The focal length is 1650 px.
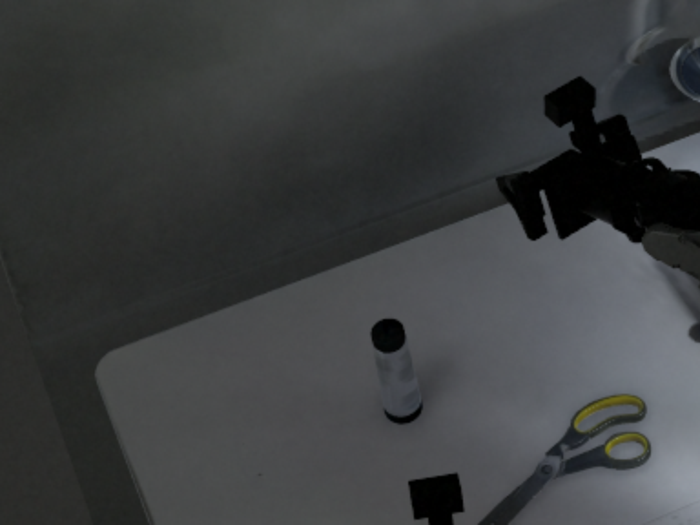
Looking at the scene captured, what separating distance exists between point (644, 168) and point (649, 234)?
9.4 cm

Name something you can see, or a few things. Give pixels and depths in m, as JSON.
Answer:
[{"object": "white thread cone", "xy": [405, 411], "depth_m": 1.766}]

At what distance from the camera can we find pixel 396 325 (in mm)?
1704

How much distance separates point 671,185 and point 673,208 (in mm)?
24

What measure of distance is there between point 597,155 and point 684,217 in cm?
15.0

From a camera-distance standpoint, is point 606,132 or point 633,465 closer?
point 606,132

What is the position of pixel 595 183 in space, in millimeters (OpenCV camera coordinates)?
(223, -72, 1495)

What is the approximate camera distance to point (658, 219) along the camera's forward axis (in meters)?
1.405

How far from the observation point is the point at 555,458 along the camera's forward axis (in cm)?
172.2

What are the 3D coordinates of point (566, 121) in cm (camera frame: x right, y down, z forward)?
(19.7, -12.9, 149.5)

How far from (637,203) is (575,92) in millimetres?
132

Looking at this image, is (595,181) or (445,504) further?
(595,181)

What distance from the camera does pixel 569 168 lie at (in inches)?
59.74

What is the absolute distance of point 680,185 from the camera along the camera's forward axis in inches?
55.38

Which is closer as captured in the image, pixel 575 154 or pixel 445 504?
pixel 445 504

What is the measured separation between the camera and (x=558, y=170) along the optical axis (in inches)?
59.66

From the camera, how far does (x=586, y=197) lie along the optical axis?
1.505 metres

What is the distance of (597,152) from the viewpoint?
152.7 centimetres
